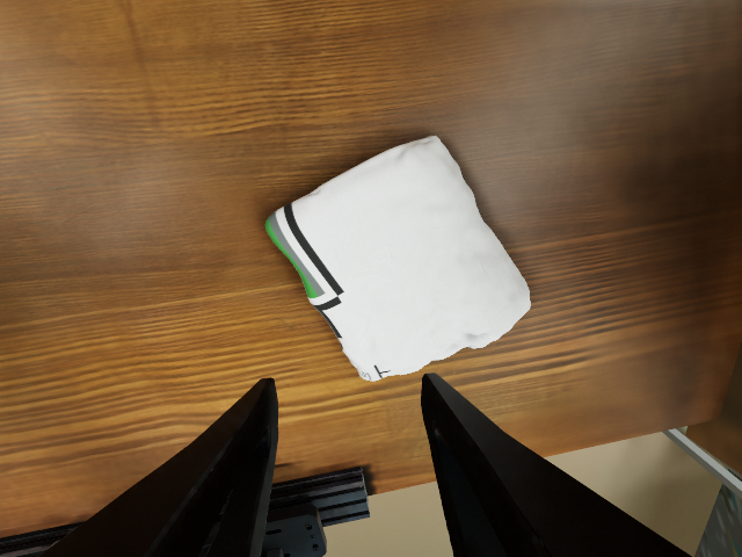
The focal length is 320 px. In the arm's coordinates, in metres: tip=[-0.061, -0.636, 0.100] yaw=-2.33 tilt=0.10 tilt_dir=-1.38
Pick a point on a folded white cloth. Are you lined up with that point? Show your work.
Folded white cloth: pixel (416, 280)
Spot straight below the gripper: (339, 253)
Gap right in the image ~ 0.058 m
Gap up in the image ~ -0.019 m
Image right, in the arm's axes = (cos(yaw), sin(yaw)) = (cos(-2.33), sin(-2.33)) = (-0.688, -0.725)
Image up, in the arm's axes = (-sin(yaw), cos(yaw)) = (0.725, -0.688)
Move = gap right * image right + gap up * image up = 0.058 * (-0.688, -0.725) + (-0.019) * (0.725, -0.688) = (-0.054, -0.029) m
Target = tip + move = (-0.061, -0.636) + (-0.054, -0.029) = (-0.115, -0.665) m
Length of the move = sqrt((-0.054)**2 + (-0.029)**2) = 0.061 m
Lined up (within 0.02 m)? 0.061 >= 0.02, so no
